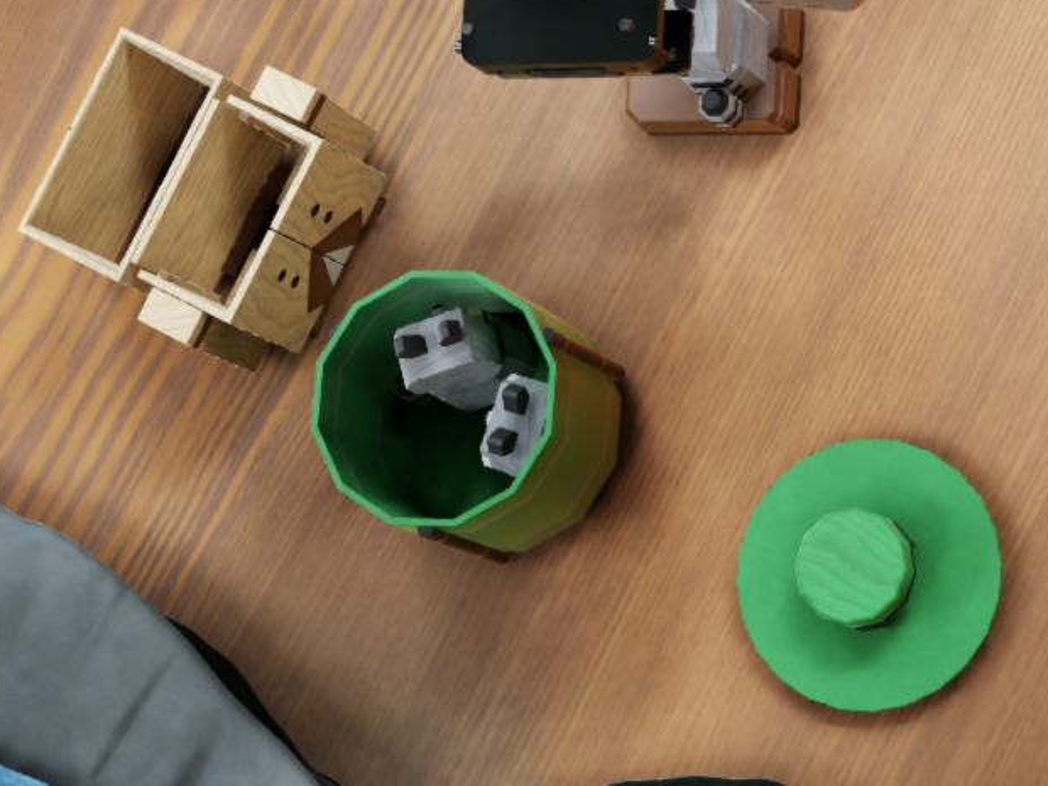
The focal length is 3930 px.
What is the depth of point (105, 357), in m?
1.47
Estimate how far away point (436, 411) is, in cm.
141.1
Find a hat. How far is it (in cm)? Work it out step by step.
Location: (879, 577)
Edge pixels: (826, 704), (913, 446)
Span in the image = √((913 − 826)² + (704 − 446)²) = 272 px
Physical span ≈ 9.4 cm
Distance = focal length × physical span ÷ span in the image = 3930 × 9.4 ÷ 272 = 135.8 cm
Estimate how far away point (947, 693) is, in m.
1.35
